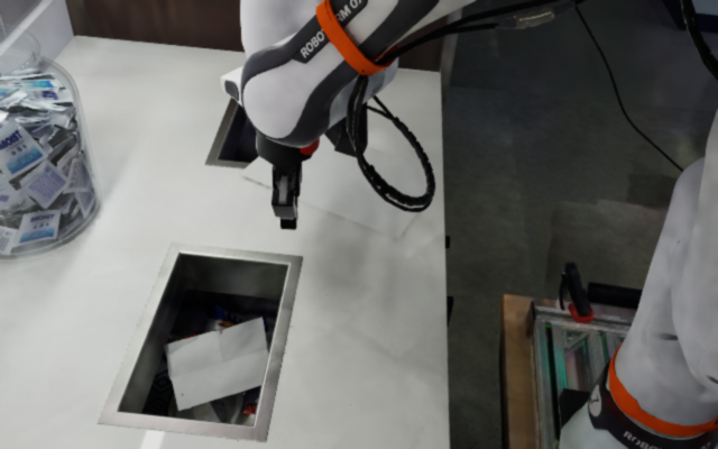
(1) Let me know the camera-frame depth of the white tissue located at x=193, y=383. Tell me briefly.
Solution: Depth: 90.5 centimetres.
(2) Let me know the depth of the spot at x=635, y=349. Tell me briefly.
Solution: Depth: 66.0 centimetres.
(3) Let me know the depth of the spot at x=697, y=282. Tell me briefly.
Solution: Depth: 52.3 centimetres.
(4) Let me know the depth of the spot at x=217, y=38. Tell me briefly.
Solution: Depth: 135.3 centimetres.
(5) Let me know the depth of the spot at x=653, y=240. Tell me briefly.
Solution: Depth: 231.8 centimetres.
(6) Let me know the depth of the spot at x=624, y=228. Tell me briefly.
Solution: Depth: 235.6 centimetres.
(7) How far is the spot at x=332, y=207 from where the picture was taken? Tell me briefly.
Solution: I'd say 103.9 centimetres.
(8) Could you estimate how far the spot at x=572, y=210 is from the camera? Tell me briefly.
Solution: It's roughly 241.0 centimetres from the lens.
